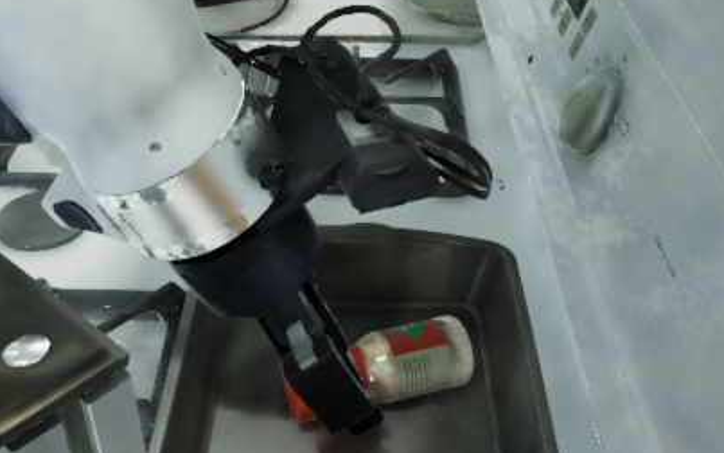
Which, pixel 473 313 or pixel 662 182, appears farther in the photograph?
pixel 473 313

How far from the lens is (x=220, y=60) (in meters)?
0.391

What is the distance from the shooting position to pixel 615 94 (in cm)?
51.6

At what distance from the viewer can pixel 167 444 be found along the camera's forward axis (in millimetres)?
481

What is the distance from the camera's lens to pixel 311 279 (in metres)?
0.525

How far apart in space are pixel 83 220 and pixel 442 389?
0.810ft

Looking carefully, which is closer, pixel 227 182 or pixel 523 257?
pixel 227 182

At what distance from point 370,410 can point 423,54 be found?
642 mm

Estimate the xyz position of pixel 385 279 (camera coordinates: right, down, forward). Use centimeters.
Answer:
(1.6, 3.8, 63.5)

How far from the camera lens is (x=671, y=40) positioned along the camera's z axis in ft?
1.555

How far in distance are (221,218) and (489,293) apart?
0.280 m

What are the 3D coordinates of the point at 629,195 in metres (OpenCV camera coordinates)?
(0.141, -0.017, 0.476)

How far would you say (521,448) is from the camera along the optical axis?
511 millimetres

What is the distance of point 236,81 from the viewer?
0.394 metres

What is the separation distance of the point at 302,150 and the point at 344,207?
36.2 centimetres

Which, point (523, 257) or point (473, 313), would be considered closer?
point (473, 313)

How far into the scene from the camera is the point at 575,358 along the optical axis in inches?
25.19
